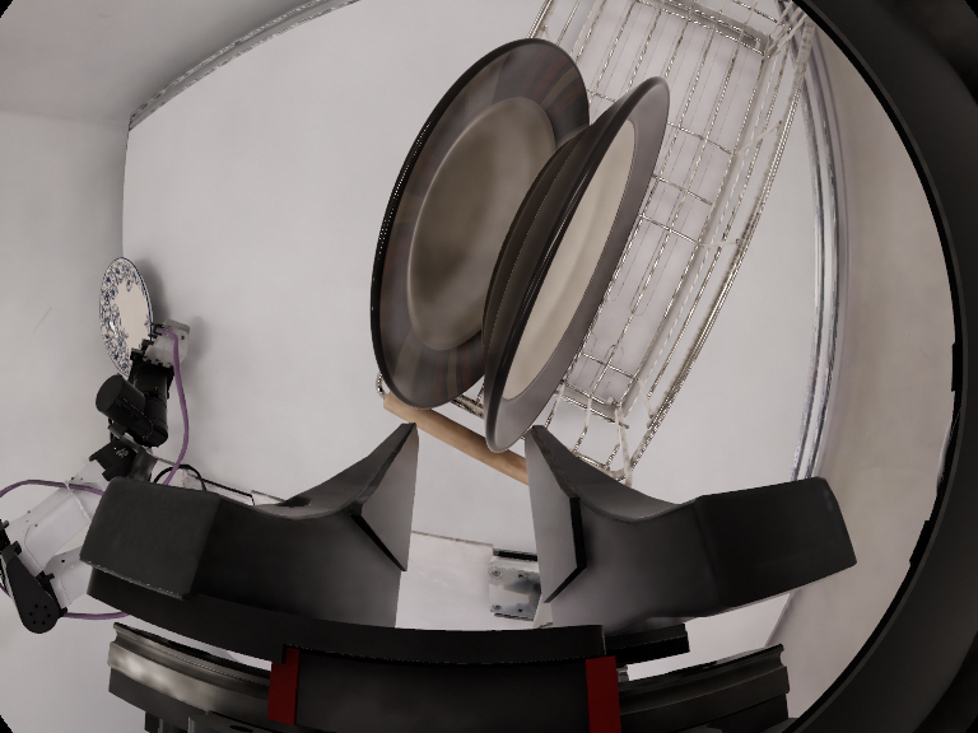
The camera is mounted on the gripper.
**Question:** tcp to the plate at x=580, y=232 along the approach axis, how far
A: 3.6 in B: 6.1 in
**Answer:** B

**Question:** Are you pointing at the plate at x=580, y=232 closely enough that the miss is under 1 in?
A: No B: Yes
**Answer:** A

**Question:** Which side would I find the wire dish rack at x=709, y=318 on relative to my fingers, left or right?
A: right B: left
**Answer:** A

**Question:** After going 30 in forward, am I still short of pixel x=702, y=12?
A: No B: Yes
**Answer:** A

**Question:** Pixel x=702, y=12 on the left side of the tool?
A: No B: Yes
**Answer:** A

